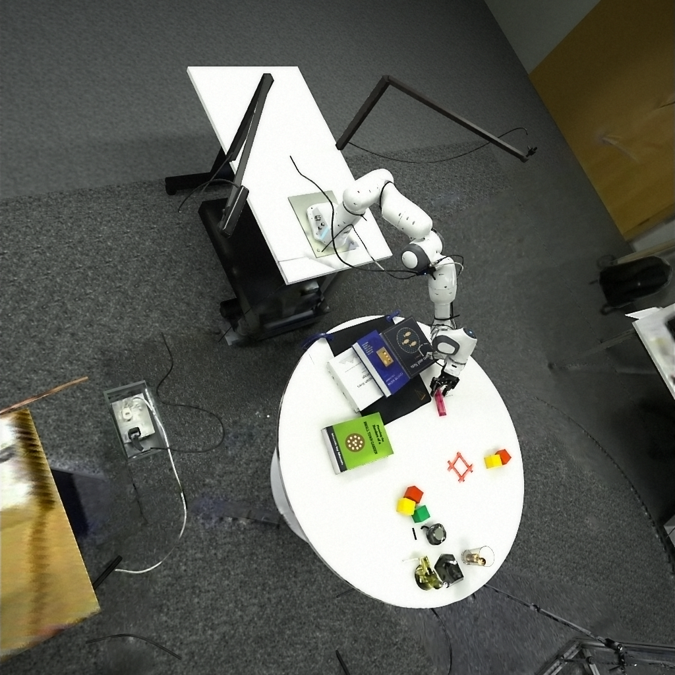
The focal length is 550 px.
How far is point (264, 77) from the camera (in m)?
1.996
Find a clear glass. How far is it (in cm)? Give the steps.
Position in the image: (480, 556)
Edges: (461, 556), (494, 556)
Span in the image = 494 - 461 = 33 px
True span: about 12.9 cm
Distance from the camera = focal length * true span / span in the image = 550 * 12.9 / 33 = 215.0 cm
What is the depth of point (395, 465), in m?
2.225
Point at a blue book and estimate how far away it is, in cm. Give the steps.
Position in the image: (387, 366)
Edges: (363, 336), (398, 389)
Span in the image = sqrt((398 - 363)^2 + (389 - 336)^2) = 64 px
True span: about 26.0 cm
Distance from the camera = focal length * true span / span in the image = 550 * 26.0 / 64 = 223.4 cm
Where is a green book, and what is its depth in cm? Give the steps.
Position in the image: (341, 441)
Edges: (350, 420), (364, 464)
Span in the image = sqrt((364 - 350)^2 + (464 - 420)^2) = 46 px
True span: about 17.6 cm
Distance from the camera = focal length * true span / span in the image = 550 * 17.6 / 46 = 210.4 cm
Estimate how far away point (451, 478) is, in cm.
232.6
